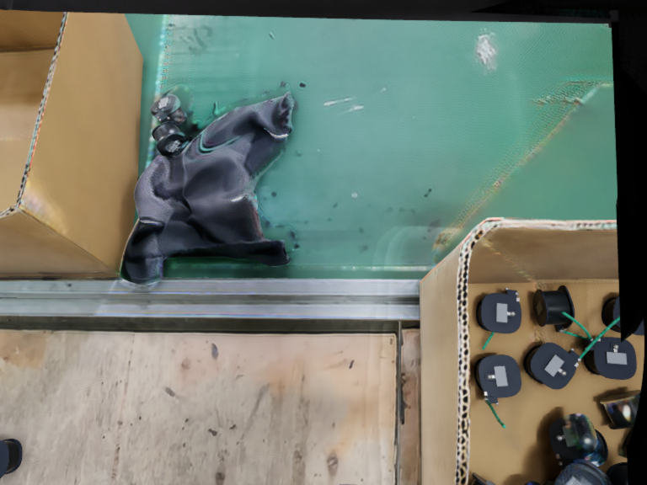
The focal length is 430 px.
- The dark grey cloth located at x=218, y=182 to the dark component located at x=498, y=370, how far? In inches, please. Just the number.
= 12.8
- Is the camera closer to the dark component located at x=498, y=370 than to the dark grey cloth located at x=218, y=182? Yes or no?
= Yes.
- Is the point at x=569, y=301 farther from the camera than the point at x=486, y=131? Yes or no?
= No.
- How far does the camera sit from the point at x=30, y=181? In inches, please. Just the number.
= 12.4
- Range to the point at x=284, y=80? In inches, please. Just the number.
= 20.8
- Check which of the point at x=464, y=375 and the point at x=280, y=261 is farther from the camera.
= point at x=280, y=261
